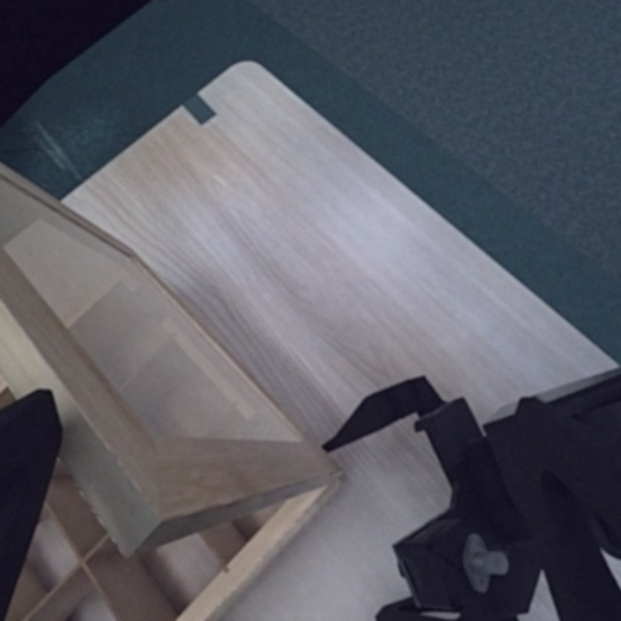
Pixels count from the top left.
In the tool frame, the up-or-down offset from the tool line to the spot at (438, 570) is 11.4 cm down.
The lateral move that lines the hand up with the spot at (70, 386) is 5.1 cm left.
In the gripper's forward direction, the gap from the tips to the spot at (283, 178) measures 39.5 cm.
The lateral shift required before the jaws line up with the spot at (283, 178) is 0.2 cm left.
The TCP must translate sideways to align with the spot at (438, 570), by 5.9 cm right.
